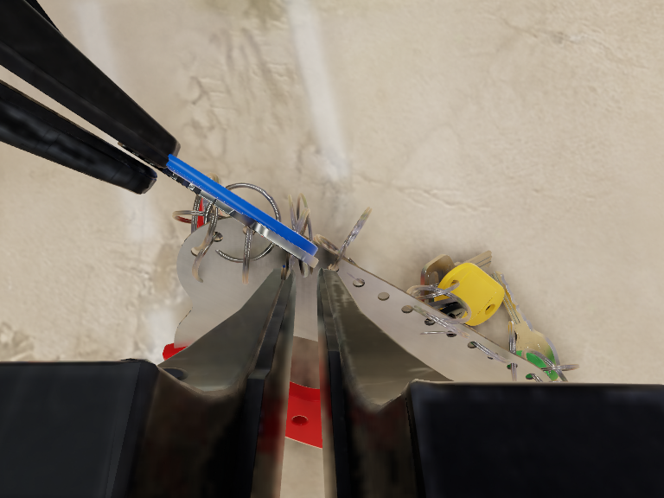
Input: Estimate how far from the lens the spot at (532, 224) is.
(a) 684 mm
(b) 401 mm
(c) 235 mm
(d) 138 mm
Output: (c) 235 mm
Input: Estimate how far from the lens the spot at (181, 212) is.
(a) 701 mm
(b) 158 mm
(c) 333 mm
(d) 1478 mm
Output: (b) 158 mm
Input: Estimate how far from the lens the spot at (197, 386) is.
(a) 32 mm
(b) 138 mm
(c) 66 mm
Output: (c) 66 mm
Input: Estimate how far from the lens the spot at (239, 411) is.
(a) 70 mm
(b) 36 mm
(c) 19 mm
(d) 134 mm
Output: (a) 70 mm
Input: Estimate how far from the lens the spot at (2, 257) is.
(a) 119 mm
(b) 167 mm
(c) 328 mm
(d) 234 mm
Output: (d) 234 mm
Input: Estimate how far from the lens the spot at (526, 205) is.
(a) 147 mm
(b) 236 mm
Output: (b) 236 mm
